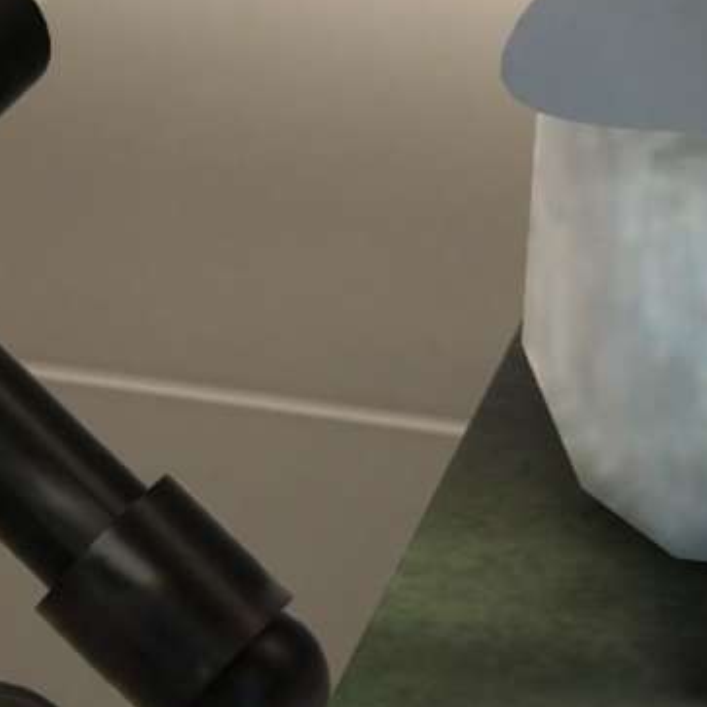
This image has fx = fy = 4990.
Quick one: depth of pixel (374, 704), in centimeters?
About 58.5 centimeters.

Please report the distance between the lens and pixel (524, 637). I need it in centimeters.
About 60.0 centimeters.

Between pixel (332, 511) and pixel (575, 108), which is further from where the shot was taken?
Pixel (332, 511).

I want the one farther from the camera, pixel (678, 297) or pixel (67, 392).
Pixel (67, 392).

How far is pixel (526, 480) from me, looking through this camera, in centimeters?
About 63.4 centimeters.

